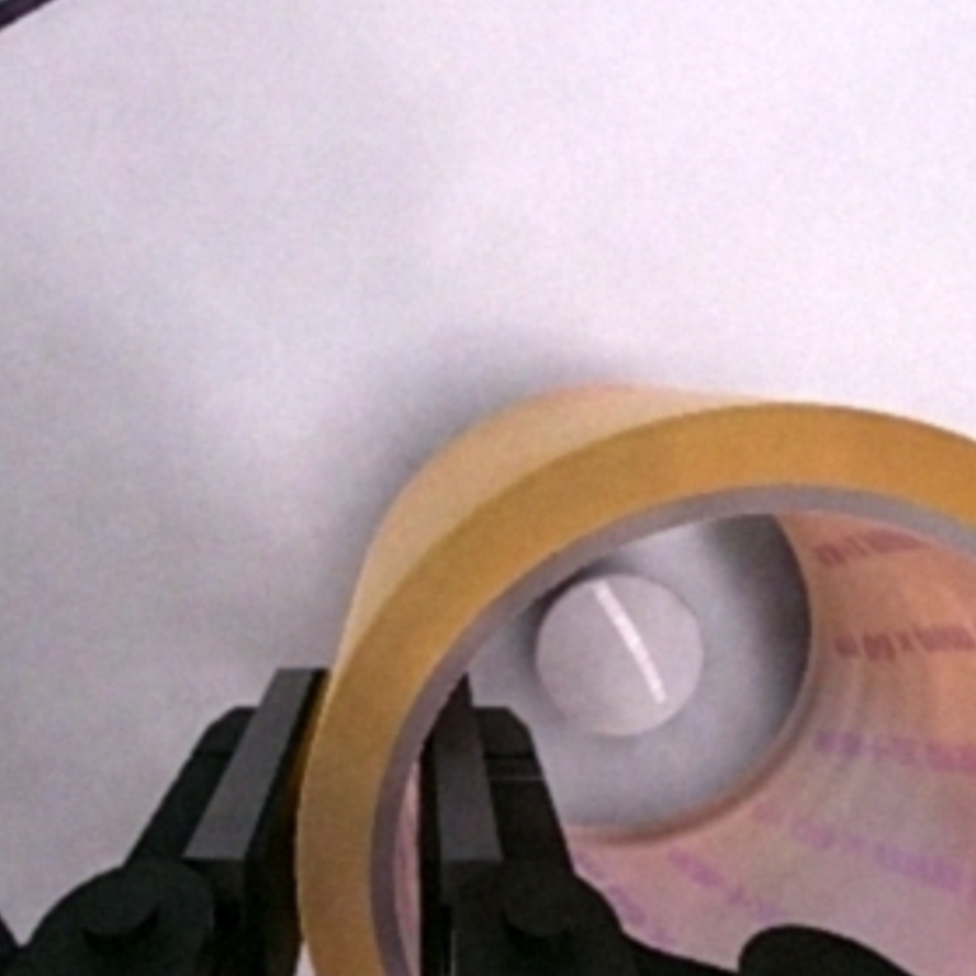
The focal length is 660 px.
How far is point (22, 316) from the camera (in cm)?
11.8
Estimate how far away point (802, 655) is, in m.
0.12
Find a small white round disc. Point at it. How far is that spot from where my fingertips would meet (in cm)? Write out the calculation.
Where the fingertips would meet: at (369, 767), depth: about 8.4 cm
Small white round disc: at (613, 648), depth: about 11.1 cm
Ahead = object depth - fingertip depth = 11.1 - 8.4 = 2.7 cm
Right of the fingertips: about 3.9 cm
Down from the fingertips: about -0.6 cm
Total distance = sqrt(ahead^2 + right^2 + down^2) = sqrt(2.7^2 + 3.9^2 + (-0.6)^2) = 4.8 cm
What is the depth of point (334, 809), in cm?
6.5
